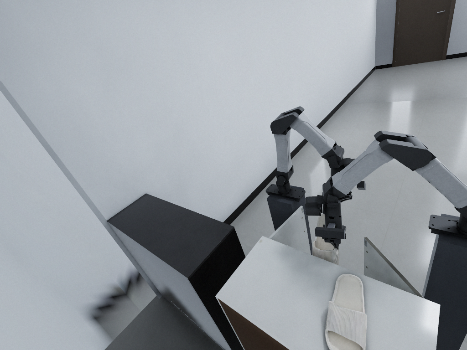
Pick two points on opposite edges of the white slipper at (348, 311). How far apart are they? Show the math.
Actual size ≈ 10.3 cm
Opposite edges: (328, 311), (364, 311)
Apparent size = 364 - 328 = 36 px
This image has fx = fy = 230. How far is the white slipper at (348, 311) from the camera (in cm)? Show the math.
Depth = focal length * actual size / apparent size = 230 * 10.3 / 36 = 65.8 cm
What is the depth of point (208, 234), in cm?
111.2
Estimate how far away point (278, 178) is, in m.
1.083
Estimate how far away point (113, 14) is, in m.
1.370
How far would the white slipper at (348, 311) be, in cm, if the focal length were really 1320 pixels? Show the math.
Depth = focal length * actual size / apparent size = 1320 * 10.3 / 36 = 377.7 cm
